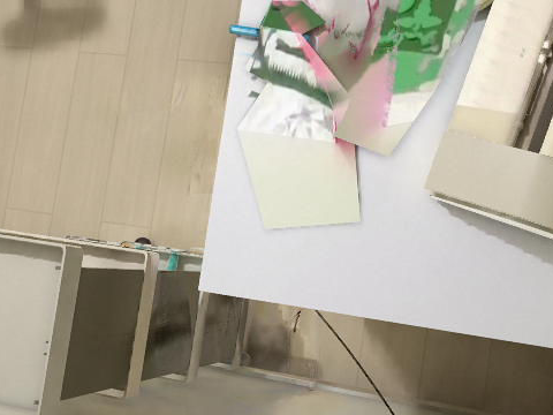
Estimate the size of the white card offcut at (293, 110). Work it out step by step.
True size: about 30.0 cm
Opposite edges: (287, 31), (303, 225)
Size in the image = sqrt((303 - 287)^2 + (225 - 31)^2) = 195 px
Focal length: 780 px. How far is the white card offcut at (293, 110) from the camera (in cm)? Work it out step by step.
Distance from the camera = focal length * true size / size in the image = 780 * 30.0 / 195 = 120.0 cm
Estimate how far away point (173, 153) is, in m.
2.066
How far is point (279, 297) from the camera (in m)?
1.177
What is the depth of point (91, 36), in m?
2.164
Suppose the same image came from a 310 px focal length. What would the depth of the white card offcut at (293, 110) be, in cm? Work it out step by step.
Distance from the camera = focal length * true size / size in the image = 310 * 30.0 / 195 = 47.7 cm
